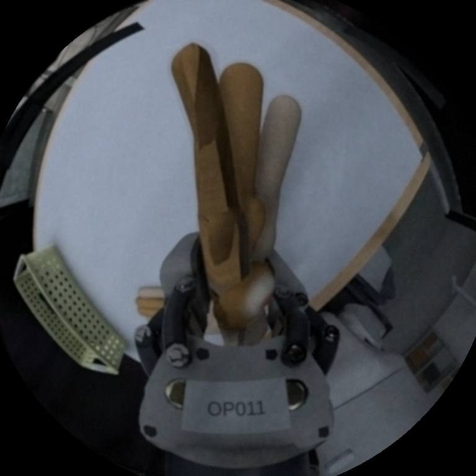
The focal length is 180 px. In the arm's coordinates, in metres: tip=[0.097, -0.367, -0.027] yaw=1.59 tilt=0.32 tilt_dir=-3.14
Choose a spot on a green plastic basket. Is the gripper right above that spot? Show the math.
Green plastic basket: at (54, 264)
Where the gripper would land: (237, 221)
Offset right in the image ≈ -0.331 m
Offset up in the image ≈ -0.056 m
Image right, in the arm's axes = (cos(yaw), sin(yaw)) = (cos(1.59), sin(1.59)) = (-0.019, 1.000)
Image up, in the arm's axes = (-sin(yaw), cos(yaw)) = (-1.000, -0.019)
Move = offset right × image right + offset up × image up = -0.331 × (-0.019, 1.000) + (-0.056) × (-1.000, -0.019) = (0.062, -0.330) m
New position = tip + move = (0.097, -0.367) + (0.062, -0.330) = (0.159, -0.697) m
Distance to move = √(0.062² + (-0.330)²) = 0.336 m
Lined up (within 0.02 m)? 0.336 ≥ 0.02, so no
